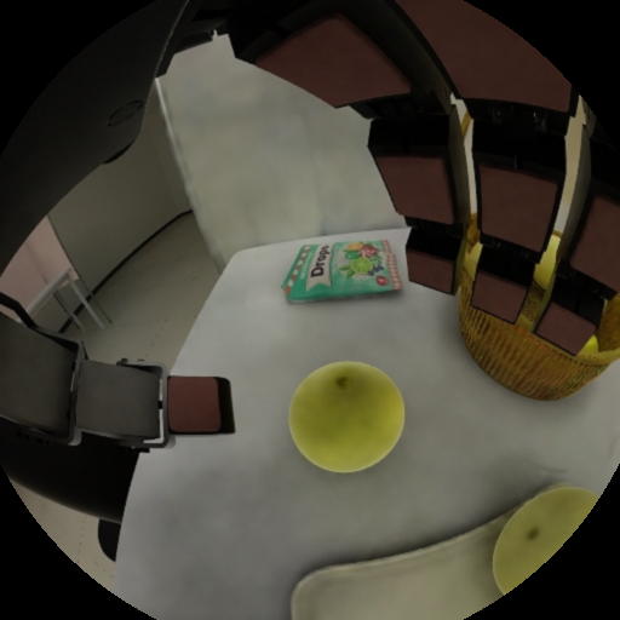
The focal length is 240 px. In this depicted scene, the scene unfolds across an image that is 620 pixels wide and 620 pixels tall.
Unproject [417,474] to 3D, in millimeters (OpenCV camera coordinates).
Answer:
(76, 116, 129)

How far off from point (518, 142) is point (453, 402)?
0.616ft

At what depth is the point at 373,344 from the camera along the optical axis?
0.749 ft

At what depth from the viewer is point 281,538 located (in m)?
0.11

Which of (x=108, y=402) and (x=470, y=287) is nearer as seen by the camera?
(x=108, y=402)

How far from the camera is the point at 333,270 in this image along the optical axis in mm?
299

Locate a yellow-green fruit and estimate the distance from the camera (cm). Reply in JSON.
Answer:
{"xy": [326, 422], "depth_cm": 10.8}

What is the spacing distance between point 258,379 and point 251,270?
22.3 centimetres

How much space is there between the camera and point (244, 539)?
10.9cm

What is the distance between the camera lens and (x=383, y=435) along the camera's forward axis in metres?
0.11

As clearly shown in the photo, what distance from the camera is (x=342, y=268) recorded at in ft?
0.98

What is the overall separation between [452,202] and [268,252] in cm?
39.6

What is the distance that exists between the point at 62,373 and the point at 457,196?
0.15 m

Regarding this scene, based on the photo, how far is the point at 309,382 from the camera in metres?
0.13

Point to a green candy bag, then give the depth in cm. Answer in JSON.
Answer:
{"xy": [305, 281], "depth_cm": 30.1}

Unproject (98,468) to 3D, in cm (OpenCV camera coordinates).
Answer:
(-25.9, 19.3, 16.1)

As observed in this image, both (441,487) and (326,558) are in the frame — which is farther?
(441,487)

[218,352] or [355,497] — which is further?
[218,352]

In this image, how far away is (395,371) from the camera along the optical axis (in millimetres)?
200
